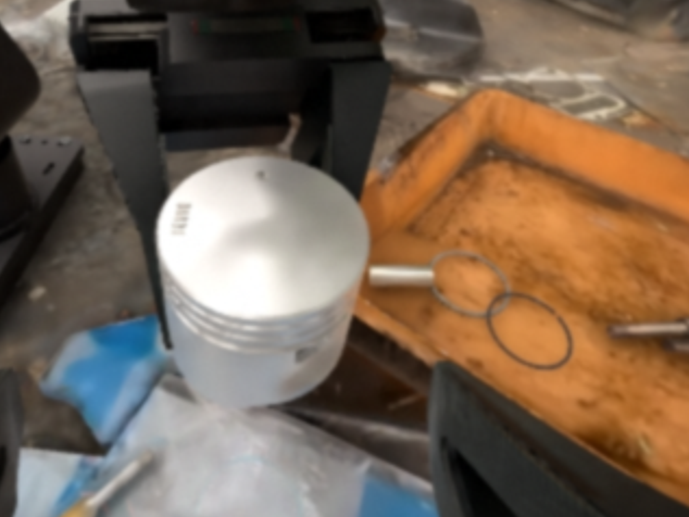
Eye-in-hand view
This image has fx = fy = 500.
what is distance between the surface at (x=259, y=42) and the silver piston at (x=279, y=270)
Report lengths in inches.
2.8
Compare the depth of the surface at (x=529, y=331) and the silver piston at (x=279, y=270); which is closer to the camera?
silver piston at (x=279, y=270)
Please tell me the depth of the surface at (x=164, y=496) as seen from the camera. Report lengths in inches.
10.6
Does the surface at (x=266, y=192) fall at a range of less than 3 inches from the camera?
No.
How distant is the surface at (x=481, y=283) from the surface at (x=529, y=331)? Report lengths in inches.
1.6
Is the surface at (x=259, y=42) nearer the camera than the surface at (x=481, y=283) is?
Yes.
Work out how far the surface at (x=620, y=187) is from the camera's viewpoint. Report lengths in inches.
18.4
